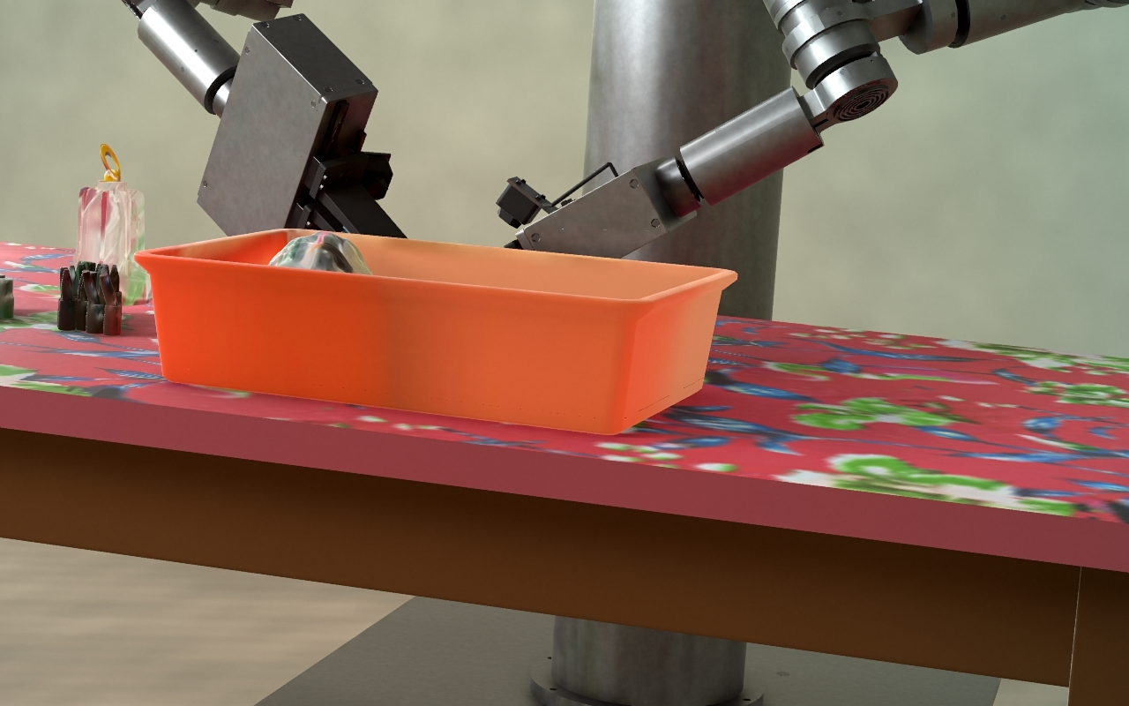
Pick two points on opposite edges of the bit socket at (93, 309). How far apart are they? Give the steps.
True span ~ 3.2 cm
Edges: (92, 280), (95, 333)
Apparent span = sqrt((95 - 92)**2 + (333 - 280)**2) = 53 px
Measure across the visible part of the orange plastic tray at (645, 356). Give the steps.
True span ~ 30.5 cm
Edges: (153, 303), (708, 356)
Apparent span = sqrt((708 - 153)**2 + (356 - 303)**2) = 558 px
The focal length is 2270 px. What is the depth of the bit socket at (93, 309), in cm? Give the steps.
Distance from the camera = focal length * true span / apparent span = 2270 * 3.2 / 53 = 137.1 cm
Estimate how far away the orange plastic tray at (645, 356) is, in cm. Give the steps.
Distance from the camera = focal length * true span / apparent span = 2270 * 30.5 / 558 = 124.1 cm
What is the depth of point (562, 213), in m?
1.360
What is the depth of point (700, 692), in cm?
177.2
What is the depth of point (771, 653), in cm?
198.4
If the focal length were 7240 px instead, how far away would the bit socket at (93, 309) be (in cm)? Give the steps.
Distance from the camera = focal length * true span / apparent span = 7240 * 3.2 / 53 = 437.1 cm
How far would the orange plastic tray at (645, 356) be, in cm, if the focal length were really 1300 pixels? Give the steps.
Distance from the camera = focal length * true span / apparent span = 1300 * 30.5 / 558 = 71.1 cm
